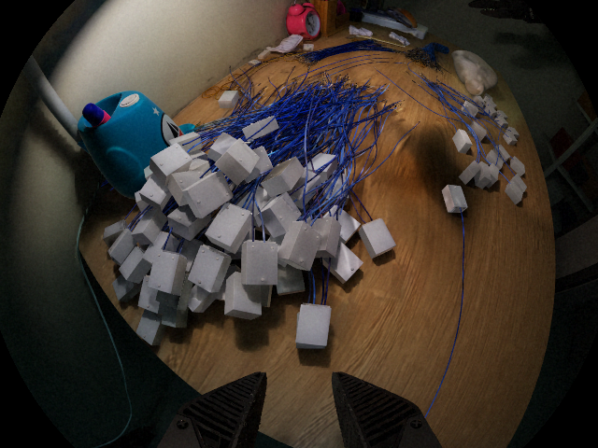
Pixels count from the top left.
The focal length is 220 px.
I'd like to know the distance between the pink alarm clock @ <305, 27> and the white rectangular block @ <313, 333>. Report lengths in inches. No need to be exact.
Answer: The distance is about 24 inches.
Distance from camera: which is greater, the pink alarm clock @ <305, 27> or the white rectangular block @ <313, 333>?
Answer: I'd go with the pink alarm clock.
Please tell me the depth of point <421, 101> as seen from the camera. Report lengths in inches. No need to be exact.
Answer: The camera is 13 inches from point <421, 101>.
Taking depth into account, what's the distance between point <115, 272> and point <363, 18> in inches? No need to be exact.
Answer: 42 inches
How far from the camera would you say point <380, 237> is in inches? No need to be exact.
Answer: About 8 inches from the camera.
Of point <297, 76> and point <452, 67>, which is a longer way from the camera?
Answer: Point <452, 67> is deeper.
